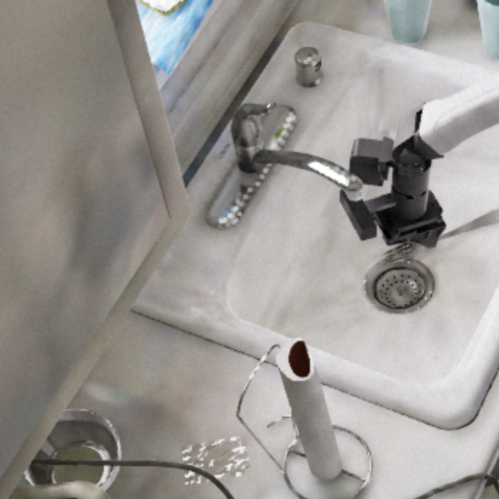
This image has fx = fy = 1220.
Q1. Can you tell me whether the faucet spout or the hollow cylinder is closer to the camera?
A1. The hollow cylinder.

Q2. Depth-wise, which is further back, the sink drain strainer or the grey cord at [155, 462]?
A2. The sink drain strainer.

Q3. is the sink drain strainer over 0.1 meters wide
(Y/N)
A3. N.

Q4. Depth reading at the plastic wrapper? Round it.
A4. 1.7 meters.

